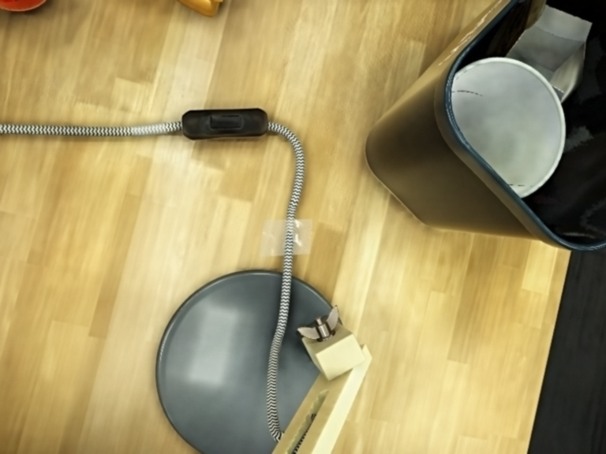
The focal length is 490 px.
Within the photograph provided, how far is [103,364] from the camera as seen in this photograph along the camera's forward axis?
1.199ft

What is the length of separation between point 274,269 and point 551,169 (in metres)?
0.207

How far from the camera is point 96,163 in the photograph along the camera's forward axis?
36.5cm

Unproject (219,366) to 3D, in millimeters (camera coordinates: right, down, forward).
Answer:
(-62, 105, 371)

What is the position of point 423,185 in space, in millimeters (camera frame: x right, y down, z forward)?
(80, -28, 330)

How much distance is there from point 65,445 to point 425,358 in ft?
0.933

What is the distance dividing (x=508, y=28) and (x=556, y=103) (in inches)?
2.58

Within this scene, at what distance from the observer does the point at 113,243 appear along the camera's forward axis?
0.367 m

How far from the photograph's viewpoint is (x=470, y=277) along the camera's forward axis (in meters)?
0.420

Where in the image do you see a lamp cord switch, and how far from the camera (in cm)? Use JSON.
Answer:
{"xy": [218, 126], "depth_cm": 36.1}

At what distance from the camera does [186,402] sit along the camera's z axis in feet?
1.205

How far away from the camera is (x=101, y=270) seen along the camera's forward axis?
365 mm

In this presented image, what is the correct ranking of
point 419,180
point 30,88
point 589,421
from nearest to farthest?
point 419,180 < point 30,88 < point 589,421

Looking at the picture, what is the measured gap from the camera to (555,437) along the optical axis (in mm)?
1243

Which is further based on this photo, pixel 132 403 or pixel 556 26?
pixel 132 403

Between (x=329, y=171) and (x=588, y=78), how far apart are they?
0.215 m

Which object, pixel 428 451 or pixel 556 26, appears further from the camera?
pixel 428 451

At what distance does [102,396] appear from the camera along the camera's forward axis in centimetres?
36.5
